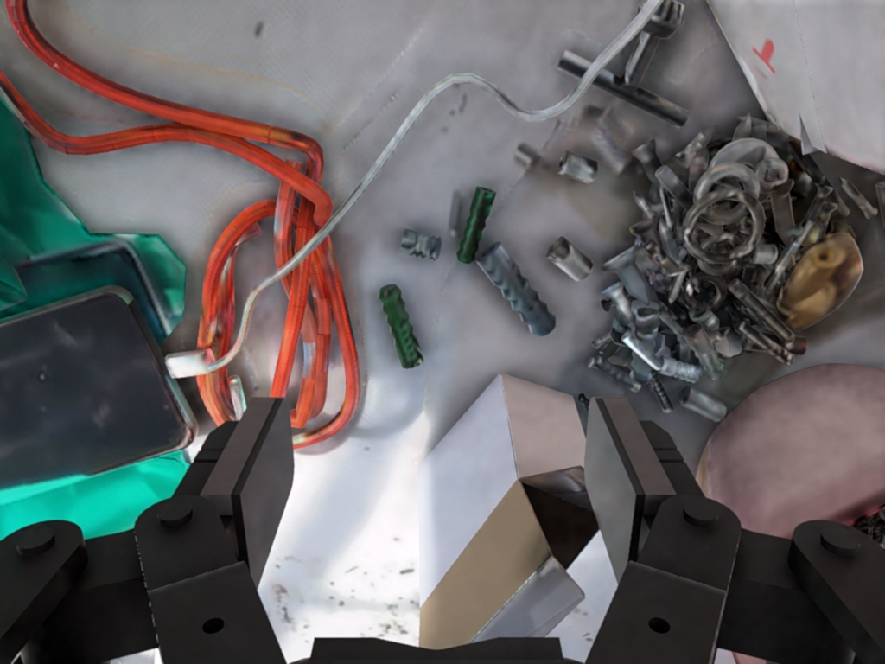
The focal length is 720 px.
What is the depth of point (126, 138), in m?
0.259
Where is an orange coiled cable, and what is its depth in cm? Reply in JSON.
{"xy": [313, 205], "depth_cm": 27.4}
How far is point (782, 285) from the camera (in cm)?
27.6
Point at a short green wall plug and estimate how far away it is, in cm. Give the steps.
Pixel: (476, 225)
Endpoints: (463, 262), (487, 187)
Apparent size = √((487 − 463)² + (262 − 187)²) = 79 px
Actual size ≈ 3.0 cm
Distance = focal length × actual size / apparent size = 720 × 3.0 / 79 = 27.3 cm
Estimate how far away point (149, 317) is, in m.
0.298
